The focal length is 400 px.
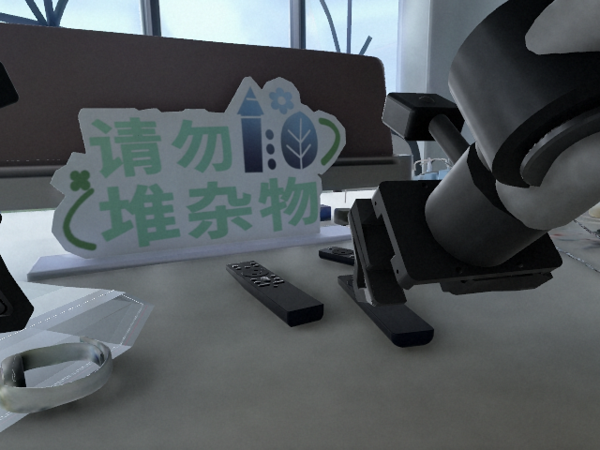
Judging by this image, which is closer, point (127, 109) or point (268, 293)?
point (268, 293)

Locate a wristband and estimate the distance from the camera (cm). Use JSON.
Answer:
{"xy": [11, 395], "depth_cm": 23.4}

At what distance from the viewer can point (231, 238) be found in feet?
2.088

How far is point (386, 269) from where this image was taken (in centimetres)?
24.4

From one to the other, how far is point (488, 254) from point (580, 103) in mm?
108

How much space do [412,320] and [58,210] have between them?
1.512ft

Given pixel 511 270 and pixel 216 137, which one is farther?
pixel 216 137

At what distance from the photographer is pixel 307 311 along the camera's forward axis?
359 mm

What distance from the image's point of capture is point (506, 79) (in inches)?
5.22

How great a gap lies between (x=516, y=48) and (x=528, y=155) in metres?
0.035

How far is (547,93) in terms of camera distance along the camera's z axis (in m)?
0.122

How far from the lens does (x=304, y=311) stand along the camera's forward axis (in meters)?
0.357

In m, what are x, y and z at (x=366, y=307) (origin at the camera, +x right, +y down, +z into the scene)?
(0.060, 0.076, 0.367)

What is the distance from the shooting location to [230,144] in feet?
1.977

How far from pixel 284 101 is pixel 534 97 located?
1.749 ft

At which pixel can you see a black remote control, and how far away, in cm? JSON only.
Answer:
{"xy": [278, 289], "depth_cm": 40.7}

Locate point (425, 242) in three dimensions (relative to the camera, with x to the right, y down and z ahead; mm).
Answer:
(70, 10, 225)

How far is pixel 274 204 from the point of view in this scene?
2.148 feet

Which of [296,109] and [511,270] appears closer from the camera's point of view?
[511,270]
